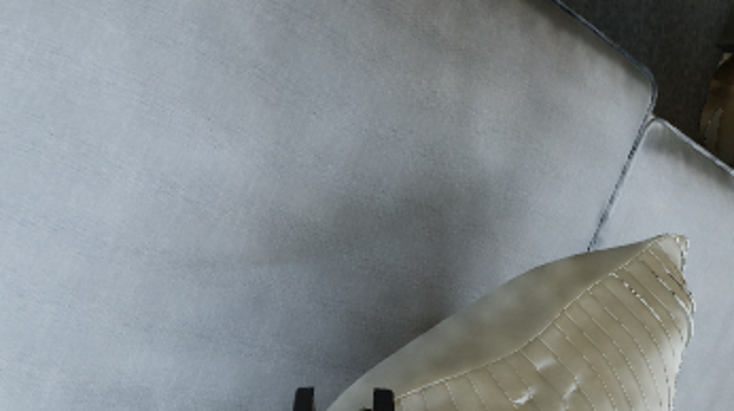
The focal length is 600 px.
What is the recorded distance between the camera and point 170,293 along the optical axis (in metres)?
0.363

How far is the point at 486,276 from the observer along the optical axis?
48.8cm

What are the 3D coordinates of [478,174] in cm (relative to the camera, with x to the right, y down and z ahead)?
(8.5, -2.4, 46.2)

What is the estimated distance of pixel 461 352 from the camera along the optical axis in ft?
0.820

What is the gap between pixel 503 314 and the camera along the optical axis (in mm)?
277

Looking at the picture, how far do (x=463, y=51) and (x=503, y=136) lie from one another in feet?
0.245

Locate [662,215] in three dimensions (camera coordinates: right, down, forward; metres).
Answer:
(0.287, 0.009, 0.585)

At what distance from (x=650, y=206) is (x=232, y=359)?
41.6cm

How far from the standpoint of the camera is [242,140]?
367 mm

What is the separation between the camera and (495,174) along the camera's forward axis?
0.470 metres

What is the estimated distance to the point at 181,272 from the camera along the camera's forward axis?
363 mm

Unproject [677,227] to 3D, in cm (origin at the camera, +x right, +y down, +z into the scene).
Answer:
(30.7, 2.1, 59.6)

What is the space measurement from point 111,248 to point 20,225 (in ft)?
0.155

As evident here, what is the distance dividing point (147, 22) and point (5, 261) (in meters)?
0.148

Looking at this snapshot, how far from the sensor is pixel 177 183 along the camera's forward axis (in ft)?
1.153

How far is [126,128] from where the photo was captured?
0.332 meters
